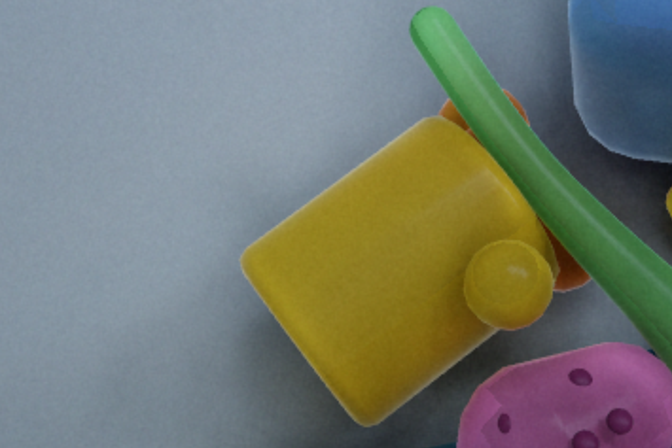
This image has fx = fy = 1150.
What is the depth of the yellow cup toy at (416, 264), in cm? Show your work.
Real size ≈ 4.8 cm
Edge pixels: (300, 351), (518, 190)
Size in pixels = √((518 - 300)² + (351 - 190)²) = 271 px
Depth = focal length × real size / size in pixels = 1150 × 4.8 / 271 = 20.4 cm
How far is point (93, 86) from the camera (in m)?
0.28
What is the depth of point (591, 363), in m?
0.20
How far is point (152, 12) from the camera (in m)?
0.28
